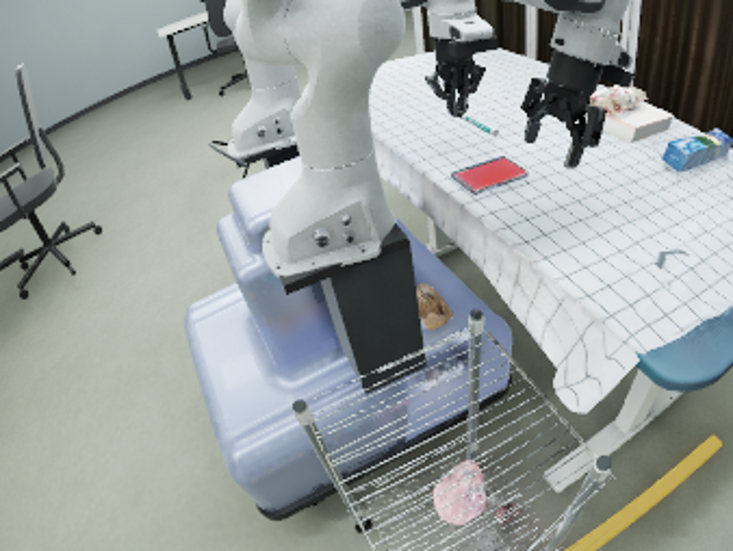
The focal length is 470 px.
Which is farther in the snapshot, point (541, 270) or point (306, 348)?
point (306, 348)

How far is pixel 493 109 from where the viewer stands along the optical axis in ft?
3.62

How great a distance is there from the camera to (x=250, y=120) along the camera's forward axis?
1057 millimetres

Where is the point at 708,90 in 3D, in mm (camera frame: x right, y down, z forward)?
(1111, -666, 1216)

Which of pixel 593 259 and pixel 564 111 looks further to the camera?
pixel 593 259

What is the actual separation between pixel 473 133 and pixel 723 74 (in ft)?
3.27

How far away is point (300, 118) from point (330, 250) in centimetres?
20.7

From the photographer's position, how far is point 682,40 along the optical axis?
1.16 meters

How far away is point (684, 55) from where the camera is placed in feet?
3.90

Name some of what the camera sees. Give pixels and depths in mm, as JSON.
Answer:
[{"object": "white box", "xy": [638, 118], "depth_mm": 916}, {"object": "blue box", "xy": [710, 148], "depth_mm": 782}]

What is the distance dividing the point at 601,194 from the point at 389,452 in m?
0.74

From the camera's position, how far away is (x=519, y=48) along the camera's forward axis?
1.72m

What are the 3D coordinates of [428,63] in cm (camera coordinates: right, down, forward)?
(18.7, -71.3, 147.7)

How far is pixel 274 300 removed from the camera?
90.0 cm

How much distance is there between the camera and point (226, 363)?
3.623 feet

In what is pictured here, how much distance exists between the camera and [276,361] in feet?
3.30

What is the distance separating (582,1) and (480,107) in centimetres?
67.1

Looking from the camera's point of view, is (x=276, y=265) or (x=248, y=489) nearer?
(x=276, y=265)
